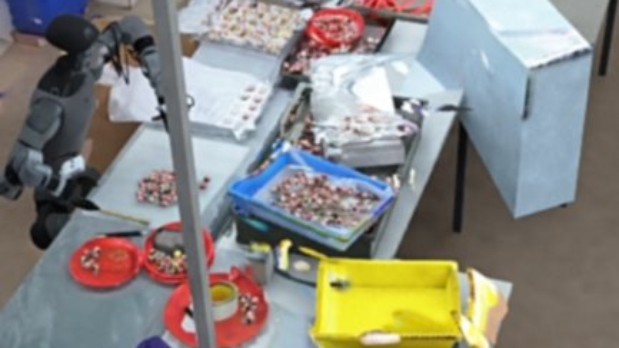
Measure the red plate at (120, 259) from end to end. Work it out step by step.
True span ≈ 18.9 cm
Edges: (68, 265), (141, 259)
Apparent span = √((141 − 68)² + (265 − 259)²) = 73 px
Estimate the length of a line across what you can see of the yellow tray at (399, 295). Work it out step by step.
True span ≈ 33.2 cm
Edges: (316, 303), (460, 306)
Apparent span = √((460 − 316)² + (306 − 303)²) = 144 px
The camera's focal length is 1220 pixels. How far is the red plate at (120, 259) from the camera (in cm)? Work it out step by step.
Depth = focal length × true span ÷ apparent span = 1220 × 18.9 ÷ 73 = 315.9 cm
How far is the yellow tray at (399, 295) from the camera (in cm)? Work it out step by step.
Depth = focal length × true span ÷ apparent span = 1220 × 33.2 ÷ 144 = 281.3 cm
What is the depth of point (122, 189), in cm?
340.1
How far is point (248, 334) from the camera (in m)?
2.93
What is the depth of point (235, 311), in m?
2.96
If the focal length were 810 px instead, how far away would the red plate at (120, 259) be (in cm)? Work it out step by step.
Depth = focal length × true span ÷ apparent span = 810 × 18.9 ÷ 73 = 209.7 cm
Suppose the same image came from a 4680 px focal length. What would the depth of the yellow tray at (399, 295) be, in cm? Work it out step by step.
Depth = focal length × true span ÷ apparent span = 4680 × 33.2 ÷ 144 = 1079.0 cm
